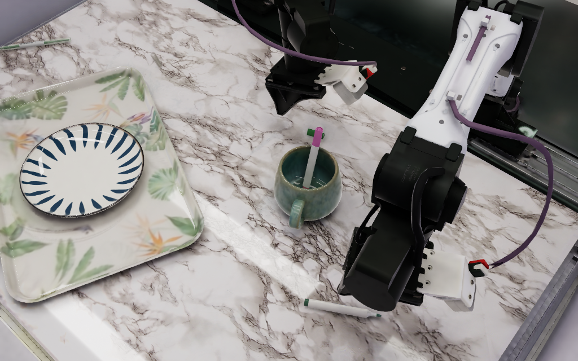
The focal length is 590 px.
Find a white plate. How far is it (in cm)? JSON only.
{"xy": [107, 173], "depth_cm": 100.5}
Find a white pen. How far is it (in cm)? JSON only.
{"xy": [317, 302], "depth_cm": 85.6}
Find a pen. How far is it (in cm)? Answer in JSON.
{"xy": [23, 45], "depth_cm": 121.8}
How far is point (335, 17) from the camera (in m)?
1.280
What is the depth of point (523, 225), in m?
0.951
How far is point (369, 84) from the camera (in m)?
1.152
